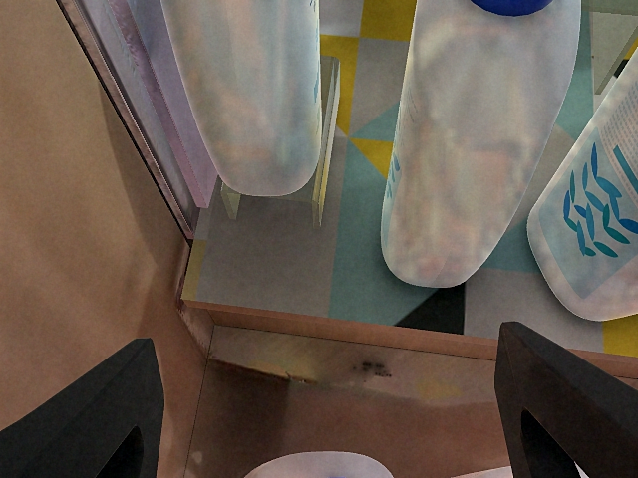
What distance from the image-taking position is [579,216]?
34.2 cm

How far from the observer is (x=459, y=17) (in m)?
0.242

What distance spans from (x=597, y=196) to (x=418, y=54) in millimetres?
124

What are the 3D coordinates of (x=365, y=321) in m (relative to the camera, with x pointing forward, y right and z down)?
(0.405, 0.028, 0.049)

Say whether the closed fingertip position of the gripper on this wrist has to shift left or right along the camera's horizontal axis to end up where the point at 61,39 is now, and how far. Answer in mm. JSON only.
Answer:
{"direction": "left", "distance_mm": 92}

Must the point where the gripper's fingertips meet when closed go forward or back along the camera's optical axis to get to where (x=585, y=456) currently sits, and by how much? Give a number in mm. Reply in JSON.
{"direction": "back", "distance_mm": 36}

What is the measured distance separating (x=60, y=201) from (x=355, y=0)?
31.7cm

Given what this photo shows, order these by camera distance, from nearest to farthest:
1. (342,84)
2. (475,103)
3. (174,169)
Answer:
(475,103), (174,169), (342,84)

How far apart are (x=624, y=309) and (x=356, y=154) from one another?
0.189 m

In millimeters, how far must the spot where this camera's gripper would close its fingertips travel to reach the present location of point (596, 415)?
49

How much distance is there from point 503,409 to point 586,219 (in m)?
0.250

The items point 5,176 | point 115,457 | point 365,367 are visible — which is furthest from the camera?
point 365,367

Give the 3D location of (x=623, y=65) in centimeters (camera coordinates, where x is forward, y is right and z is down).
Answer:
(46.9, 21.2, -12.1)

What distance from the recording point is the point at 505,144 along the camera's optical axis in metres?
0.259

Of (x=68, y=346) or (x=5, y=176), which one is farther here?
(x=68, y=346)

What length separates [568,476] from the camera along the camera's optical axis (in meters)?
0.097

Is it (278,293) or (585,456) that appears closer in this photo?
(585,456)

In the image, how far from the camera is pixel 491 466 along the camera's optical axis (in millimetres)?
506

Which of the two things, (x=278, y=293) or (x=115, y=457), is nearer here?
(x=115, y=457)

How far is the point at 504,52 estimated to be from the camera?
9.50 inches

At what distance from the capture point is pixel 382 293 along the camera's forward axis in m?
0.411

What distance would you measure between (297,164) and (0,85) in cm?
16.6

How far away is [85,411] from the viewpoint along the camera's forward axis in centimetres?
8.1

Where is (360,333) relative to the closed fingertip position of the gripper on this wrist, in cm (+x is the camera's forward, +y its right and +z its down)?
(40.0, 3.0, 5.1)

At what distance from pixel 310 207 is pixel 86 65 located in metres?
0.199

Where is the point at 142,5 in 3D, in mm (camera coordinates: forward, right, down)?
(272, -71, -94)

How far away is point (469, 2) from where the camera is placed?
23.9 cm
